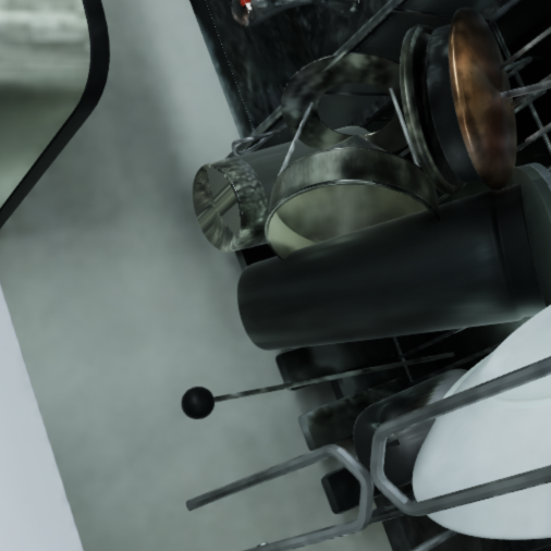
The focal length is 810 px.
(1) Could you estimate how far the black tumbler @ (536,236) is from the camera? Use inches. Roughly is fine.
Solution: 18
(2) Which is further into the scene, point (250,279) or the copper disc @ (470,103)?
Solution: point (250,279)
(3) I want to know how far point (83,448) is from the camera. Use inches. Roughly is fine.
Solution: 20
(4) Determine whether point (10,138) or point (117,148) is closer to the camera.
Solution: point (10,138)
(5) For this image, determine the depth of point (185,253). Use inches. Roughly is fine.
Solution: 24
(6) what is distance of point (407,137) to the camera
Use inches. Roughly is fine.
Solution: 19
(7) Give me the range from the camera to point (106,48). Use inches. Roughly is fine.
Solution: 15
